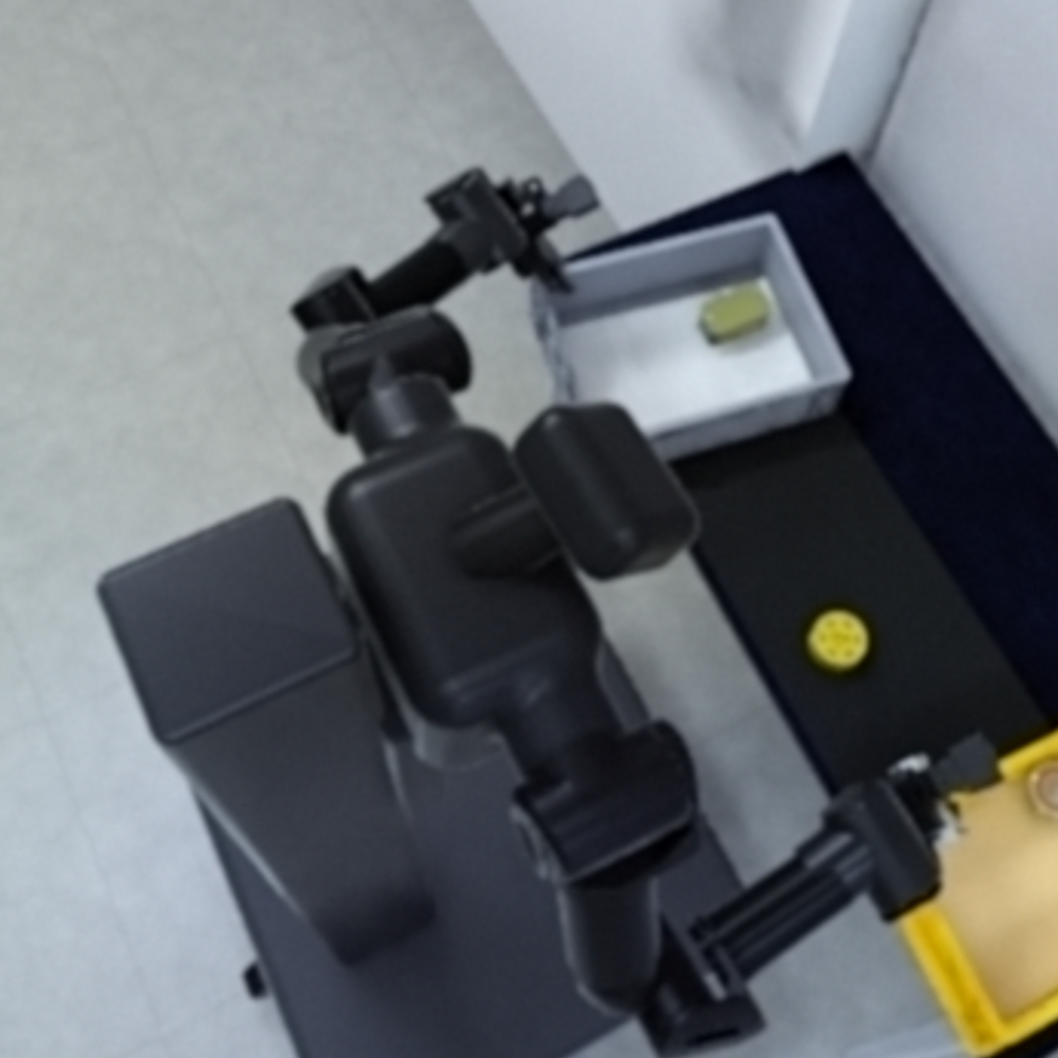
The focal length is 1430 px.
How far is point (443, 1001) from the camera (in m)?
2.180
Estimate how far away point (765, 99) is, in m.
2.360
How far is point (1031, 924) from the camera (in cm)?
181.7
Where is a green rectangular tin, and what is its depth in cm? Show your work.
Pixel: (719, 314)
Edge pixels: (699, 329), (769, 301)
Apparent span = sqrt((769 - 699)^2 + (329 - 301)^2) = 75 px
True span: about 11.6 cm
Distance = focal length * true span / apparent span = 1430 * 11.6 / 75 = 221.2 cm
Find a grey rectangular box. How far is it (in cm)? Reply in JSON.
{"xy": [759, 237], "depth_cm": 220.6}
